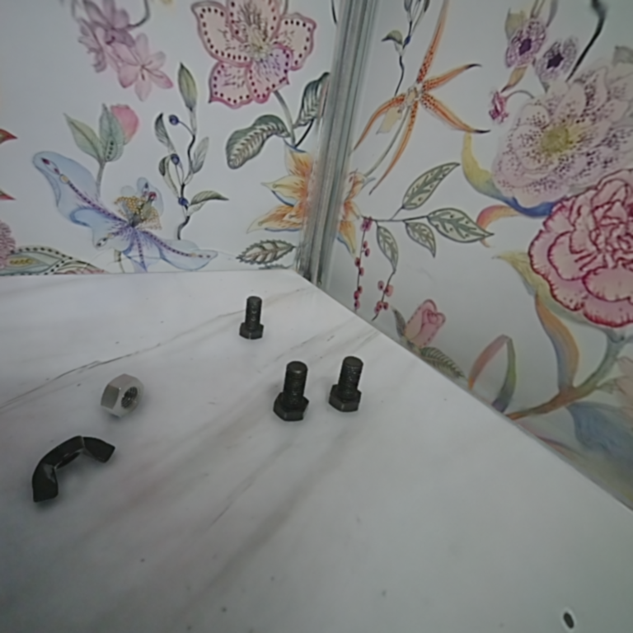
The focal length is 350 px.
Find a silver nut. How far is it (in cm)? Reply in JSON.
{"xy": [114, 396], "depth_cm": 21.5}
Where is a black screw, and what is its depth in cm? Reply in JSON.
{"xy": [294, 403], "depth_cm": 24.4}
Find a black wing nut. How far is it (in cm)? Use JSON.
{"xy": [45, 468], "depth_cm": 17.1}
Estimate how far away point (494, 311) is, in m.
0.374
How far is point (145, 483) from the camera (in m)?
0.185
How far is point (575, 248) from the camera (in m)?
0.306
